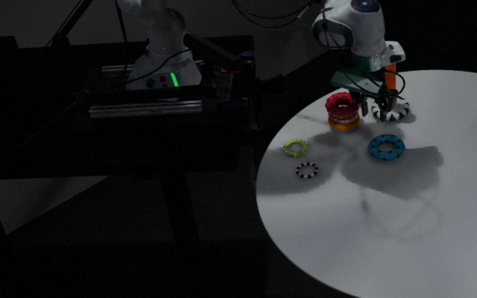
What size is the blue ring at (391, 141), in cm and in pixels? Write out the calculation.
True span ≈ 9.9 cm
Edge pixels: (367, 147), (405, 147)
Span in pixels = 405 - 367 = 38 px
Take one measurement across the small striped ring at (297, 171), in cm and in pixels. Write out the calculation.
True span ≈ 5.9 cm
Edge pixels: (296, 170), (318, 170)
Span in pixels = 318 - 296 = 22 px
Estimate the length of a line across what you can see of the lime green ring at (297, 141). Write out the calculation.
True span ≈ 6.5 cm
Edge pixels: (283, 149), (306, 146)
Span in pixels = sqrt((306 - 283)^2 + (149 - 146)^2) = 23 px
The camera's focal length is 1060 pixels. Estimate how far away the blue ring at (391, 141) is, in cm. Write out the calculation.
Distance from the camera = focal length * true span / span in pixels = 1060 * 9.9 / 38 = 276.2 cm
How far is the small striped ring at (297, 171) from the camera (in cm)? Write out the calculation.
Distance from the camera = focal length * true span / span in pixels = 1060 * 5.9 / 22 = 284.3 cm
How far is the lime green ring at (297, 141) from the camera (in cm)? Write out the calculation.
Distance from the camera = focal length * true span / span in pixels = 1060 * 6.5 / 23 = 299.6 cm
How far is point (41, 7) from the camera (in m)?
3.992
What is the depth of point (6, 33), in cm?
395.2
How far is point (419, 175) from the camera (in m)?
2.747
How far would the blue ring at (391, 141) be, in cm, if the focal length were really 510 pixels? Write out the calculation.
Distance from the camera = focal length * true span / span in pixels = 510 * 9.9 / 38 = 132.9 cm
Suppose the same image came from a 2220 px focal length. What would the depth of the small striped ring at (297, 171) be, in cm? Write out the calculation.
Distance from the camera = focal length * true span / span in pixels = 2220 * 5.9 / 22 = 595.4 cm
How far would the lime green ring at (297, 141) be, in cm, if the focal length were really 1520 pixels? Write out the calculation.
Distance from the camera = focal length * true span / span in pixels = 1520 * 6.5 / 23 = 429.6 cm
